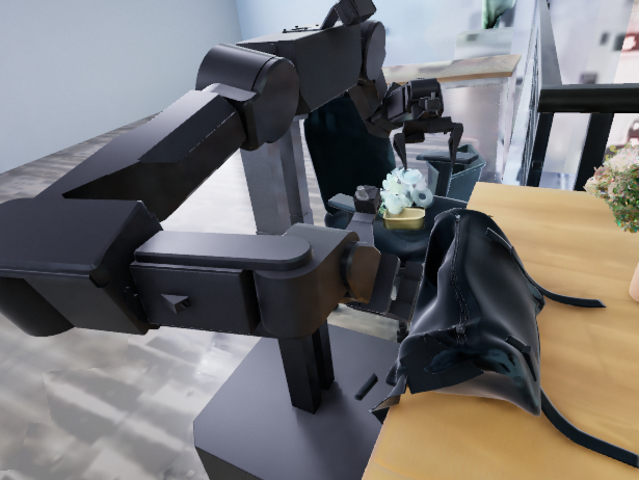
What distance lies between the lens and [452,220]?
0.838 m

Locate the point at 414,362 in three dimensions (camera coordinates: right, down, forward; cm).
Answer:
(13.3, 17.1, 57.5)

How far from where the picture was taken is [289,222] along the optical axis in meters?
0.940

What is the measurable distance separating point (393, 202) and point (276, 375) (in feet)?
2.770

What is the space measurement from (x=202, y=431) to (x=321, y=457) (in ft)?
1.240

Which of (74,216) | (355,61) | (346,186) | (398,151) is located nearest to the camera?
(74,216)

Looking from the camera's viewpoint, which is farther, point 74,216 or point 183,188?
point 183,188

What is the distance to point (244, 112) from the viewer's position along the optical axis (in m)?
0.540

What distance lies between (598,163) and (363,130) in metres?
0.992

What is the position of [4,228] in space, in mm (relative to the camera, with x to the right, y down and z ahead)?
(-276, -11, 360)

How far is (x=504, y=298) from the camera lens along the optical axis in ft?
2.240

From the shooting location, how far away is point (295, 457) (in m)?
1.143

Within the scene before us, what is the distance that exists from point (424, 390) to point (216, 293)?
0.362m

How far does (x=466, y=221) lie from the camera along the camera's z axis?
80.3 centimetres

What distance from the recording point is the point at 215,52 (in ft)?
1.877

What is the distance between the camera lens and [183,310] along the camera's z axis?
1.110 ft
